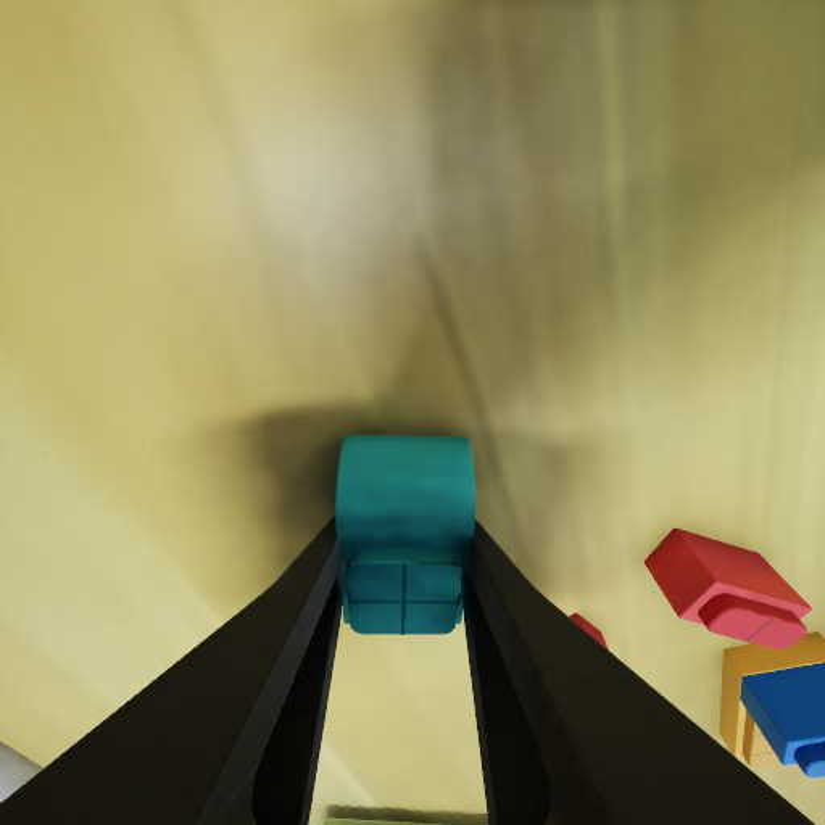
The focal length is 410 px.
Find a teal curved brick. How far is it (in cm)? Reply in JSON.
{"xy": [416, 559], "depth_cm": 9.2}
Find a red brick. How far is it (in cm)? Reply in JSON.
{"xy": [698, 571], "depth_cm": 10.9}
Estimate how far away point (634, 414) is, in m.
0.10
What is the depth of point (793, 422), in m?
0.10
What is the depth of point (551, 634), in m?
0.06
